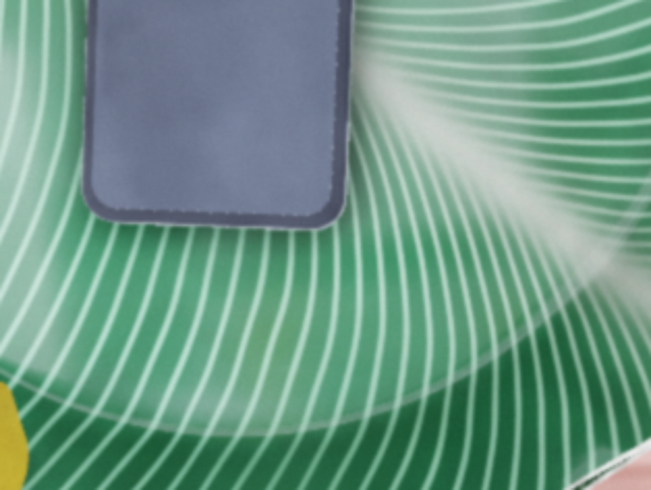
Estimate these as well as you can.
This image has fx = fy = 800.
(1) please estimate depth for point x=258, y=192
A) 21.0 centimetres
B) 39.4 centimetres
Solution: A) 21.0 centimetres
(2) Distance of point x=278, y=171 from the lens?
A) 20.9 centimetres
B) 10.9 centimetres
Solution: A) 20.9 centimetres
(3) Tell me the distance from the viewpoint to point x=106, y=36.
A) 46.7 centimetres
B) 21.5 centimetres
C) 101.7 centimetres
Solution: B) 21.5 centimetres
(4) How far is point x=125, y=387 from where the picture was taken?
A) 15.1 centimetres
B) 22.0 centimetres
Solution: B) 22.0 centimetres
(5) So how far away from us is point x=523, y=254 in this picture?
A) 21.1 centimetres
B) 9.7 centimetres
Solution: A) 21.1 centimetres
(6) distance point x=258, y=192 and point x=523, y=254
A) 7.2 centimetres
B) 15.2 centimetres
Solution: A) 7.2 centimetres
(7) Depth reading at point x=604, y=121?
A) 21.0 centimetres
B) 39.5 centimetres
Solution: A) 21.0 centimetres
